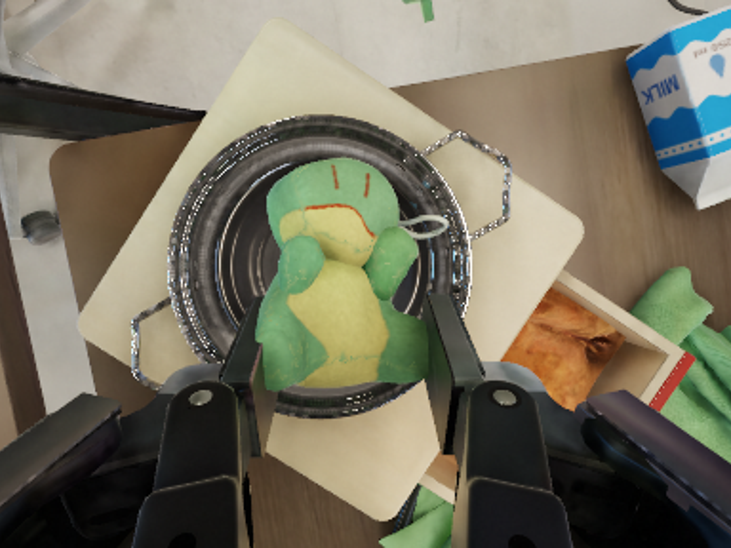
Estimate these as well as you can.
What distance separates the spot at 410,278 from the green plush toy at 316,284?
About 70 mm, straight-line.
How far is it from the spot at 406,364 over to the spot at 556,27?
~1138 mm
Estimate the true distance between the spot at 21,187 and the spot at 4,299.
My estimate is 1018 mm.
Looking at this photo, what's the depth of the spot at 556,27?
995 mm.
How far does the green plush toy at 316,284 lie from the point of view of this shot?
109 mm.
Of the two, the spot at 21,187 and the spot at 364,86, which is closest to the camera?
The spot at 364,86 is nearer.
